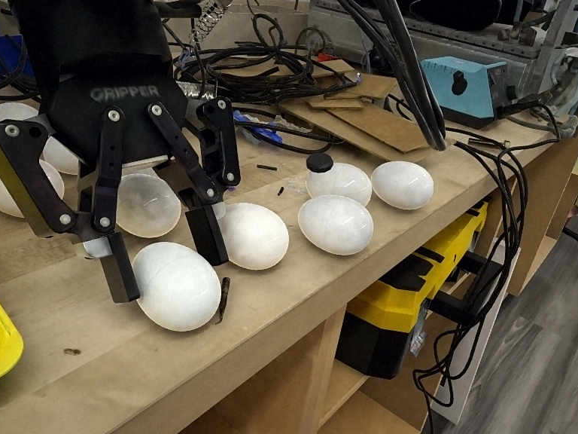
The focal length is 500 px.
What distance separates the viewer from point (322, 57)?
1034 mm

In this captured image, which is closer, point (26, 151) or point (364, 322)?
point (26, 151)

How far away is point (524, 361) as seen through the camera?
1705mm

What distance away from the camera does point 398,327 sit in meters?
0.648

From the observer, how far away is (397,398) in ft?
4.071

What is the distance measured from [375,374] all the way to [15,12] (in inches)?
23.66

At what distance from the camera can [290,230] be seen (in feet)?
1.383

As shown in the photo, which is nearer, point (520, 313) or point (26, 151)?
point (26, 151)

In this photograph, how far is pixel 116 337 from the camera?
0.290 meters

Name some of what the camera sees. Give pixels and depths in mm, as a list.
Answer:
- white egg [345,224]: 368 mm
- brown rectangular board [404,142]: 563 mm

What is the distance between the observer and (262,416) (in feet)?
1.879

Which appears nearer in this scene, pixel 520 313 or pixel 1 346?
pixel 1 346

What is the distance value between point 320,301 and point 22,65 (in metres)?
0.435

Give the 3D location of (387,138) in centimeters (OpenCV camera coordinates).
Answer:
(11.3, -9.0, 57.0)

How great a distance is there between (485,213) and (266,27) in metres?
0.608

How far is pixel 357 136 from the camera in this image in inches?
22.94

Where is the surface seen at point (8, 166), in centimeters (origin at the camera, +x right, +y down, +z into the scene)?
(-13.3, -2.4, 24.6)

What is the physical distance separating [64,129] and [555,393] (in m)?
1.759
